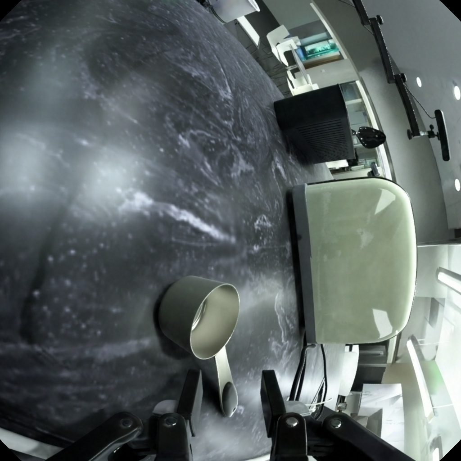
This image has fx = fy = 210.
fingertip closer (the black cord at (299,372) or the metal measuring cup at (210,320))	the metal measuring cup
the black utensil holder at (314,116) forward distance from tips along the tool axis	17 cm
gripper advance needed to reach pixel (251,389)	7 cm
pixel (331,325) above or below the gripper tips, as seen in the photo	above
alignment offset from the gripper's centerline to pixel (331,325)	15 cm right; 5 cm down
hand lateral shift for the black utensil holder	12 cm right
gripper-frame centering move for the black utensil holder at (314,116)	12 cm right; 25 cm up
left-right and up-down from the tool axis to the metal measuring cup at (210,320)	1 cm left; 3 cm up
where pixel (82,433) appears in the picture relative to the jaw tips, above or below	below
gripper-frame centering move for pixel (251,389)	2 cm right; 7 cm down
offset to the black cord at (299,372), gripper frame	9 cm right; 9 cm down; 11 cm forward
